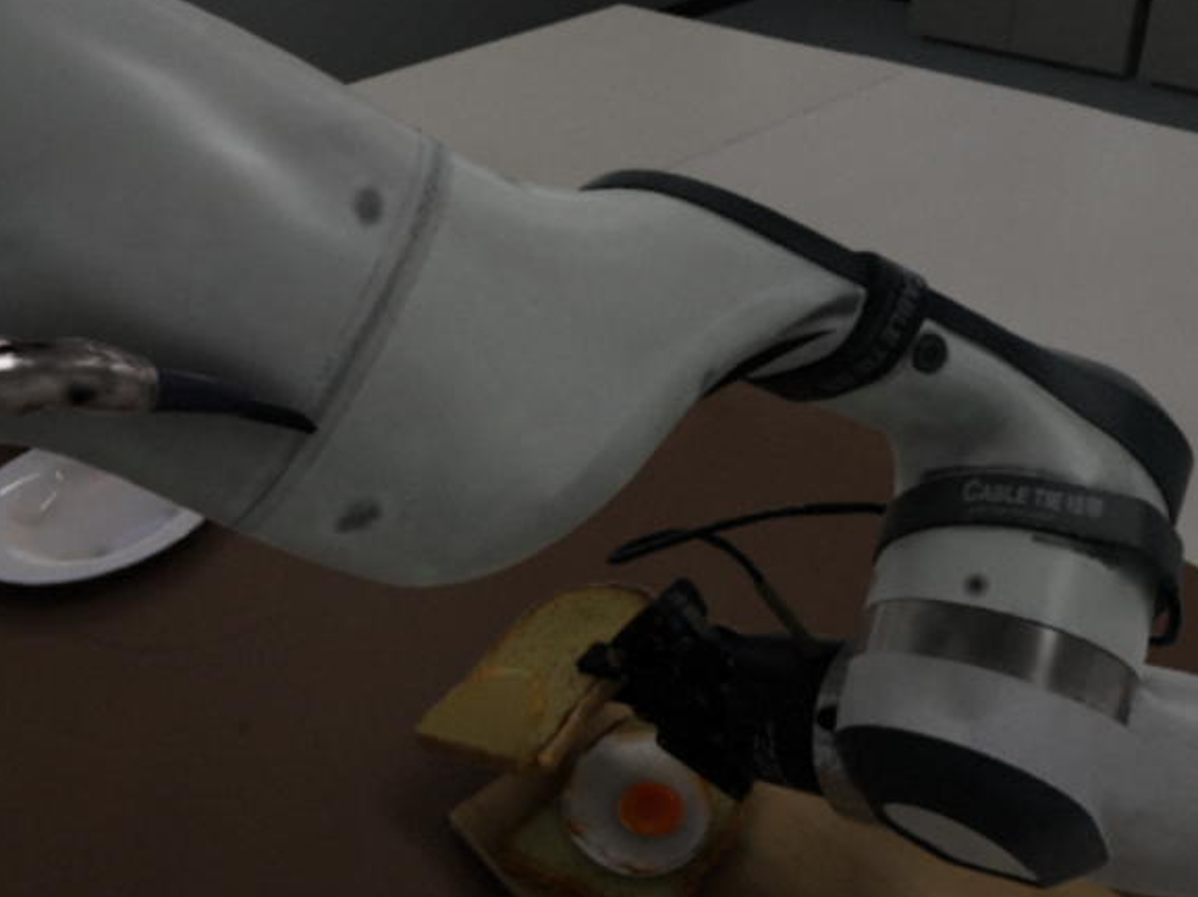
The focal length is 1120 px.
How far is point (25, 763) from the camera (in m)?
0.76
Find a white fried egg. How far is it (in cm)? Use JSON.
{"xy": [646, 831], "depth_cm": 63.6}
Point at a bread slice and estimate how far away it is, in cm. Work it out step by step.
Pixel: (518, 673)
Edges: (469, 763), (638, 585)
Size in the image = sqrt((638 - 469)^2 + (763 - 585)^2) = 245 px
Physical size: about 15.0 cm
Depth = focal length * physical size / size in the image = 1120 * 15.0 / 245 = 68.6 cm
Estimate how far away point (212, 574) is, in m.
0.91
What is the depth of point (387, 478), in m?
0.25
